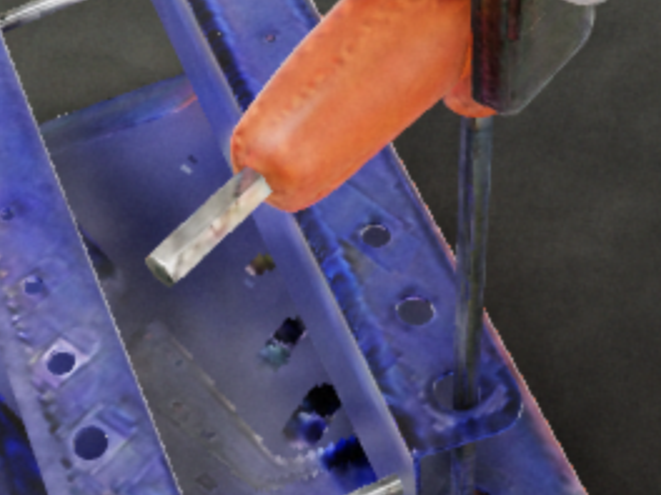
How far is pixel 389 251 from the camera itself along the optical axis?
14.57 inches

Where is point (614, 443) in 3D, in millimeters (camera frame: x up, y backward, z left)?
(-48, -432, -69)

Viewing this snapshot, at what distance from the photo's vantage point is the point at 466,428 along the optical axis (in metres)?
0.343

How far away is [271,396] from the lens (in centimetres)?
44.6

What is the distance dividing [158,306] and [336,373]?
0.279 feet

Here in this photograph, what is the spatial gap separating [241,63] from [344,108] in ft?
0.582

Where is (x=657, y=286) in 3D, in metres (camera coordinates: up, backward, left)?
(-0.010, -0.458, -0.084)

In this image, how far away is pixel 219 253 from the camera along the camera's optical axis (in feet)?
1.556

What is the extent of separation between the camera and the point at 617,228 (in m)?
0.470

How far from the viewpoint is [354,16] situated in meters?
0.236

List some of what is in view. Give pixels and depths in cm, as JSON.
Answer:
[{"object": "orange handled screwdriver", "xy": [394, 48], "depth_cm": 23.3}]

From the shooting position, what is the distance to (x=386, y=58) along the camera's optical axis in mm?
233

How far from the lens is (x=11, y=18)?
1.505 ft

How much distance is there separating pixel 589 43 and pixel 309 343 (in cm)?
12.8
